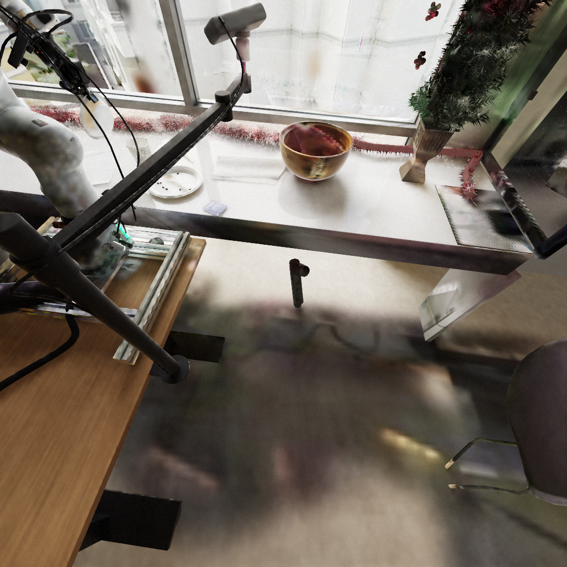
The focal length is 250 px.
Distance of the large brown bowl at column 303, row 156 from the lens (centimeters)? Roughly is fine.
92cm

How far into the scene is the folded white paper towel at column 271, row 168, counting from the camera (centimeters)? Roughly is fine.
110cm

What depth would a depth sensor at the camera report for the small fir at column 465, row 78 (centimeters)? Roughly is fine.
77cm

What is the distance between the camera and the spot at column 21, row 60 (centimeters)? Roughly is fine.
73cm

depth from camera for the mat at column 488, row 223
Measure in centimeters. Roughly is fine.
96cm

